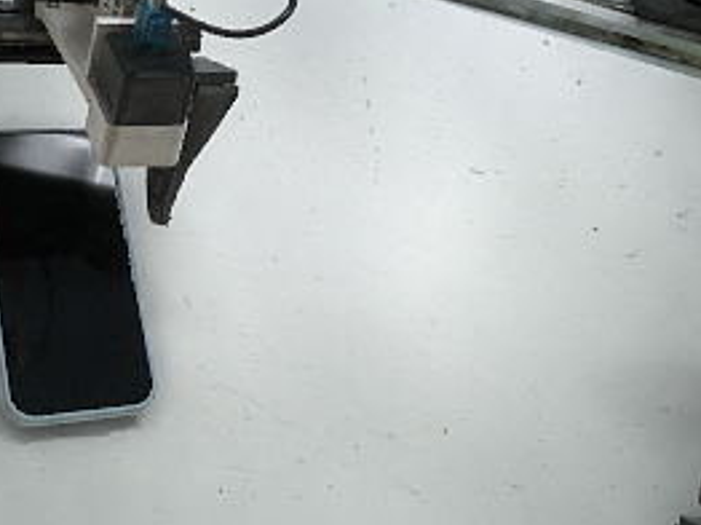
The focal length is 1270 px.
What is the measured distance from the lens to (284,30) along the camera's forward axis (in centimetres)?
73.8

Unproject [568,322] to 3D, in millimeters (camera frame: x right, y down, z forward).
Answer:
(123, 33, 747)

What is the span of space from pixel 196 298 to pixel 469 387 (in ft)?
0.52

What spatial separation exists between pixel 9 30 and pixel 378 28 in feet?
1.00

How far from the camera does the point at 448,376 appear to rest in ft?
2.29

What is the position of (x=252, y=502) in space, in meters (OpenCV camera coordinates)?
(-0.048, 0.114, 0.622)

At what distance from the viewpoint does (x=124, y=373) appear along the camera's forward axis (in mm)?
605

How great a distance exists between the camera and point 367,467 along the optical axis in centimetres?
65.6

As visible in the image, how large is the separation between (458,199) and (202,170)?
0.520 ft

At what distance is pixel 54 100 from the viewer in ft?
2.15

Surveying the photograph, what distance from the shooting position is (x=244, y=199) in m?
0.68

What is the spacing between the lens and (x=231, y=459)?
0.62 meters

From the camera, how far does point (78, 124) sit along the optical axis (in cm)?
65.5
